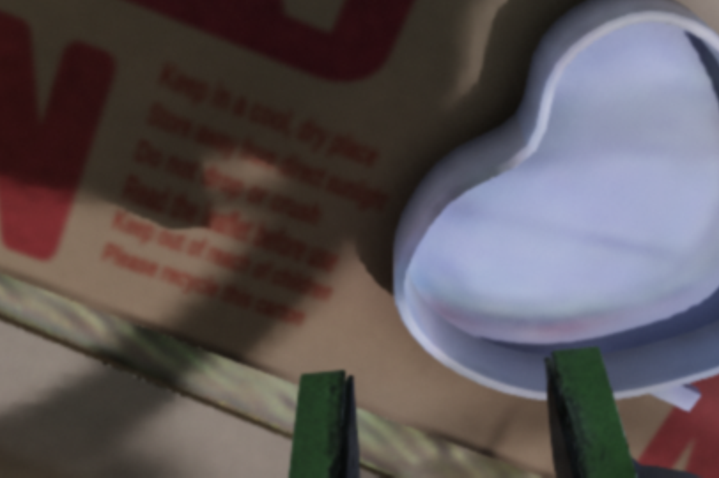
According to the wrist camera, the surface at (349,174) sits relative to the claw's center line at 16mm up.
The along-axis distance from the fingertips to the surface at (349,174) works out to 61mm.
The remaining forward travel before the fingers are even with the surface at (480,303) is 57mm.
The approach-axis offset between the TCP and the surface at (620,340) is 57mm.
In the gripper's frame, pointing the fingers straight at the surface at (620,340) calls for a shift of 41mm to the right and 24mm down.
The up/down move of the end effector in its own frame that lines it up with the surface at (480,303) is 13mm down.
